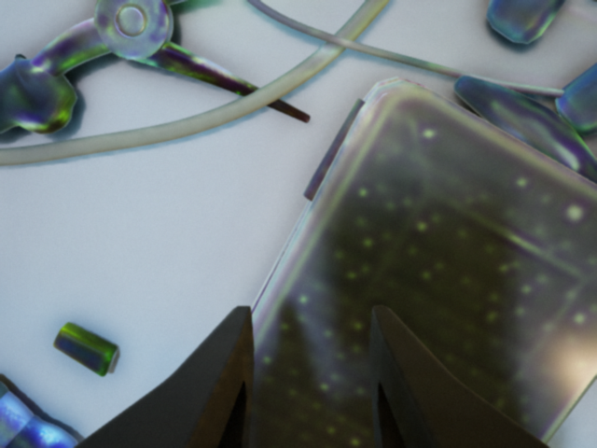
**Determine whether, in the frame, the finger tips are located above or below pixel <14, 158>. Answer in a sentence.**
The finger tips appear below pixel <14, 158> in the frame.

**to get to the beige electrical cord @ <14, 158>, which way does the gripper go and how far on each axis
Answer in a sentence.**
The beige electrical cord @ <14, 158> is 89 mm left, 6 mm up and 67 mm forward.

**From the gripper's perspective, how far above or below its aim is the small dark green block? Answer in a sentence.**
Jog 51 mm down.

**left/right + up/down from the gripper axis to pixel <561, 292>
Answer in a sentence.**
In gripper coordinates, pointing the fingers straight at pixel <561, 292> calls for a shift of 66 mm right and 15 mm down.

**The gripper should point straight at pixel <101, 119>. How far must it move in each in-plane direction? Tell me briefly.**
64 mm left and 16 mm up in the tool frame.

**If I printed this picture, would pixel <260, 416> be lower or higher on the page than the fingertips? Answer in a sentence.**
In the picture, pixel <260, 416> appears lower than the fingertips.

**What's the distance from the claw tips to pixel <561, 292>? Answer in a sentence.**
I'd put it at 75 mm.

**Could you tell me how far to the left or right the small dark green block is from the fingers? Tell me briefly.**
About 72 mm left.

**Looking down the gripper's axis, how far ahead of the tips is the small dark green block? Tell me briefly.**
Approximately 49 mm.

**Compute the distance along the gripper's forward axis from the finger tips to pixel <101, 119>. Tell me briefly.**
76 mm from the fingertips.

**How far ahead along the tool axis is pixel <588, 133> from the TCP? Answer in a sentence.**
That'd be 65 mm.

